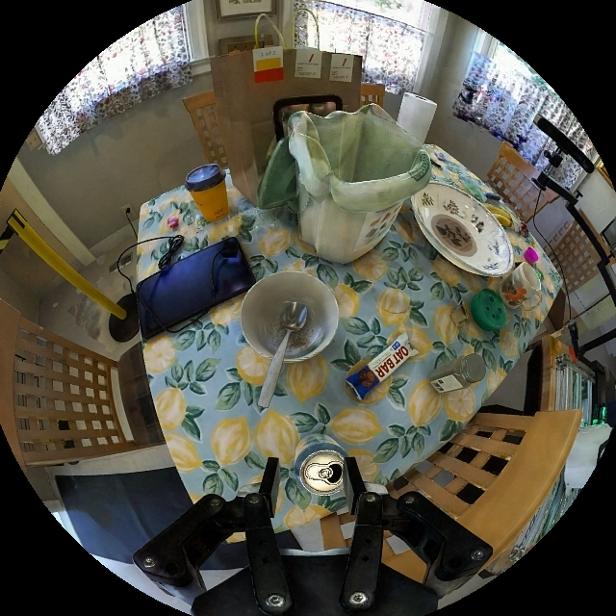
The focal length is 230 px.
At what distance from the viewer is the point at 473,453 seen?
46.0 centimetres

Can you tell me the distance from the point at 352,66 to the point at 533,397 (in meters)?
0.92

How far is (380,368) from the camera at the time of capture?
1.138 feet

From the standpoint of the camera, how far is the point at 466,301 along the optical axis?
0.42 metres

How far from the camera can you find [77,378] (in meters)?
0.40

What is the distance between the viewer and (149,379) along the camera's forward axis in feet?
1.09

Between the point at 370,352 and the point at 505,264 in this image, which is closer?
the point at 370,352

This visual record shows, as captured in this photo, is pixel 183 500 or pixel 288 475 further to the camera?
pixel 183 500

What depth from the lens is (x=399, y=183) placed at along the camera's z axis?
26.4cm

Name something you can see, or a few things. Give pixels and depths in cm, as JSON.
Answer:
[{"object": "compost bin", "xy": [362, 155], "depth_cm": 40.7}, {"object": "chair", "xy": [508, 150], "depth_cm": 65.4}, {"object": "tablet", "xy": [171, 297], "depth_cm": 39.3}, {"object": "silver spoon", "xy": [298, 313], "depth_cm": 39.0}]

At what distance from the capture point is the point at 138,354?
0.61 metres

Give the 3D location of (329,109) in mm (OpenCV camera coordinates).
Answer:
(52, -473, 392)

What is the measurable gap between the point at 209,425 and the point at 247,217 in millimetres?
453

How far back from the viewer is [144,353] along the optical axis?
1.155ft

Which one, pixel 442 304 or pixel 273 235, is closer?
pixel 442 304

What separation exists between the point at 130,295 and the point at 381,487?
168.7 centimetres

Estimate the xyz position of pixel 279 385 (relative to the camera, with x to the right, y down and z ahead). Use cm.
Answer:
(-4.5, 12.3, 34.5)

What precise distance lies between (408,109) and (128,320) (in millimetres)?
1708
